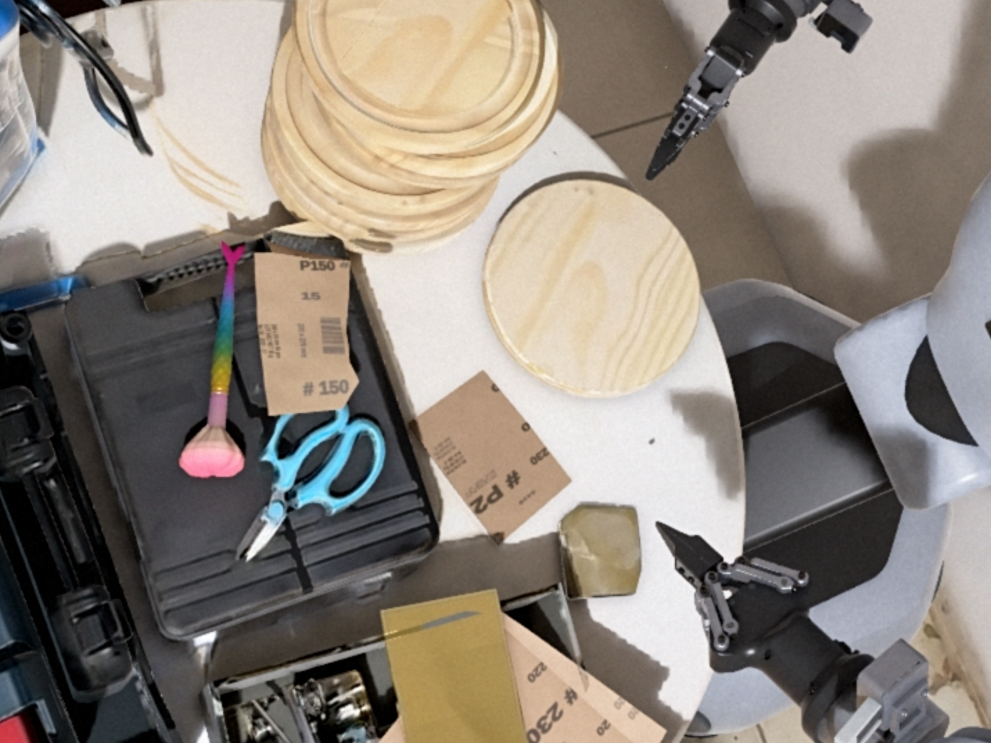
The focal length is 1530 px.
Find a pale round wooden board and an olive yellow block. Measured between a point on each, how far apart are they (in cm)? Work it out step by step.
Pale round wooden board: pixel (595, 295), depth ≈ 138.4 cm
Olive yellow block: pixel (589, 552), depth ≈ 131.9 cm
Gap across the image ≈ 22.0 cm
Depth gap = 138.4 - 131.9 = 6.5 cm
Straight-line distance = sqrt(gap across the image^2 + depth gap^2) = sqrt(22.0^2 + 6.5^2) = 22.9 cm
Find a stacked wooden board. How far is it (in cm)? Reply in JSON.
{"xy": [422, 39], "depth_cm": 123.2}
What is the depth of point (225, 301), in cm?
122.3
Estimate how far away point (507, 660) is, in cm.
118.5
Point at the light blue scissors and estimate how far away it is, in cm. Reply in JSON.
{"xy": [282, 498], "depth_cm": 119.1}
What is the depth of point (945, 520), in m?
1.928
